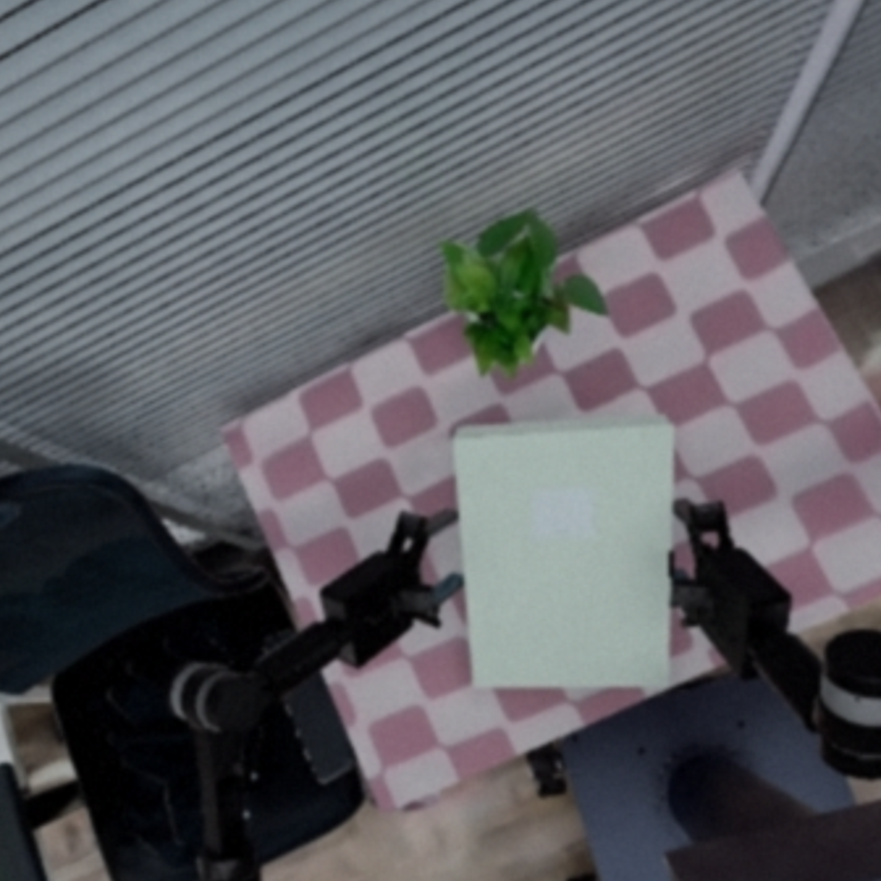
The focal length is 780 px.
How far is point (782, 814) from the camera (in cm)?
92.9
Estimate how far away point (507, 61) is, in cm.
77.8
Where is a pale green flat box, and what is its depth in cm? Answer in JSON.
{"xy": [570, 549], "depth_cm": 90.0}
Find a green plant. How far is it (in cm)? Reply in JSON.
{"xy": [504, 297], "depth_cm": 94.3}
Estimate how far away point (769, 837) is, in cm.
82.8
